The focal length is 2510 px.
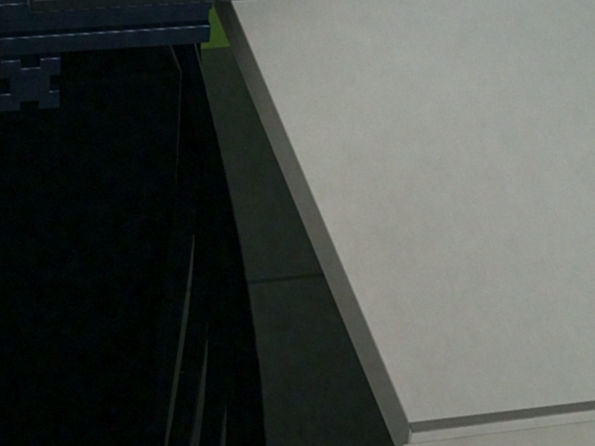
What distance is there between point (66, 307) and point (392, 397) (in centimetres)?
33.3

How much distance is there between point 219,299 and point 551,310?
24.7 centimetres

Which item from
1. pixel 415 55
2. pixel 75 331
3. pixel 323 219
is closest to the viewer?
pixel 323 219

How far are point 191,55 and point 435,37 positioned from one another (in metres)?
0.124

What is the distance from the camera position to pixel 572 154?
1.174 m

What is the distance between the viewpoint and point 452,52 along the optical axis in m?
1.236

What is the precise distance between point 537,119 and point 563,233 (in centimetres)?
8.9

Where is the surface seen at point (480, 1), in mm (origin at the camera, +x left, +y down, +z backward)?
(-93, -113, -1275)

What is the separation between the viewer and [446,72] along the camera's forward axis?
4.008 feet

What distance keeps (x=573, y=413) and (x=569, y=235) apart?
0.117 meters

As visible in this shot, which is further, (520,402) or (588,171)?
(588,171)

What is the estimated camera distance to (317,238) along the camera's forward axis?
1.135 metres

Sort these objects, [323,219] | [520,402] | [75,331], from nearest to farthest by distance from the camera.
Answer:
[520,402] → [323,219] → [75,331]

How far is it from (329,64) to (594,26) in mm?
142

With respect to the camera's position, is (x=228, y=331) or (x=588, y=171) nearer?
(x=588, y=171)

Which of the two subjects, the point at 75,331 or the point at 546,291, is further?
the point at 75,331

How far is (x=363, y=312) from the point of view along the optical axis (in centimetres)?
107.2

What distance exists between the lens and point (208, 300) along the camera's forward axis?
1.282 meters

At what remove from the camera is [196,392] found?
1270 mm

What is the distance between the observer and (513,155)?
3.840 feet

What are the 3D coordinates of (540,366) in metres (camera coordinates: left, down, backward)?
(-0.102, 0.060, -1.051)

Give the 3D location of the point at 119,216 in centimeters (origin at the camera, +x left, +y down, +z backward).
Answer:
(9.2, -0.3, -129.9)

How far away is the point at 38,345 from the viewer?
1338mm
